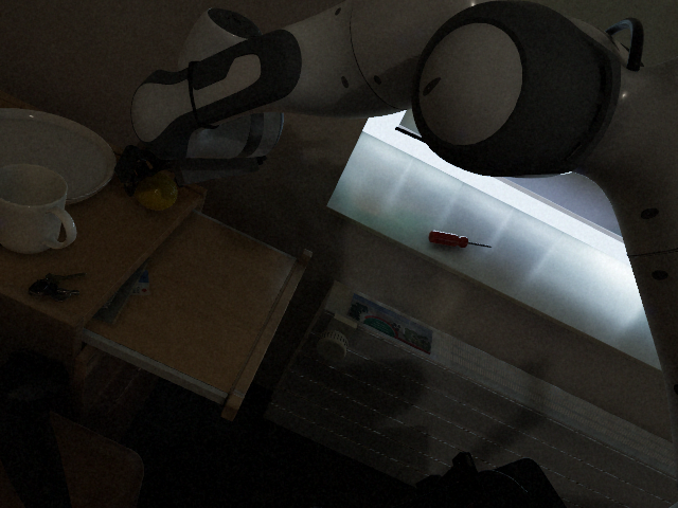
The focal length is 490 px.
Of the white mug seen at (38, 215) and the spot at (91, 222), which one is farther from the camera? -> spot at (91, 222)
Please give distance of the spot at (282, 441) from the white mug seen at (38, 215). In cm, please. Just the number. -> 103
Check whether the distance from the camera to the spot at (45, 25) exceeds 230 centimetres. (Y/N) -> N
